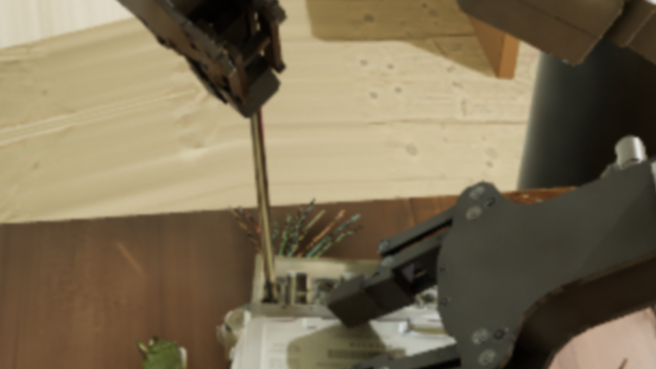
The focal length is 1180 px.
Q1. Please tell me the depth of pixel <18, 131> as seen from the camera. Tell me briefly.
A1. Depth: 86.1 inches.

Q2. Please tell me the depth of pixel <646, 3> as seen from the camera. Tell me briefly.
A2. Depth: 12.4 inches.

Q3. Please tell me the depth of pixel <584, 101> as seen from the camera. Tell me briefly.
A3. Depth: 28.6 inches.

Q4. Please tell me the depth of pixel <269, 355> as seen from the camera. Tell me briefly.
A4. Depth: 18.2 inches.

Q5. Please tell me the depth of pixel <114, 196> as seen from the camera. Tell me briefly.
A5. Depth: 77.3 inches.

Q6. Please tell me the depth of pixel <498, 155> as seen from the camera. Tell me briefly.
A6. Depth: 79.6 inches.

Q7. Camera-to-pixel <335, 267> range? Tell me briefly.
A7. It's 19.9 inches away.

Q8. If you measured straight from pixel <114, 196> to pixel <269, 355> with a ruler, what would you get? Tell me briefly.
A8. They're about 60.5 inches apart.

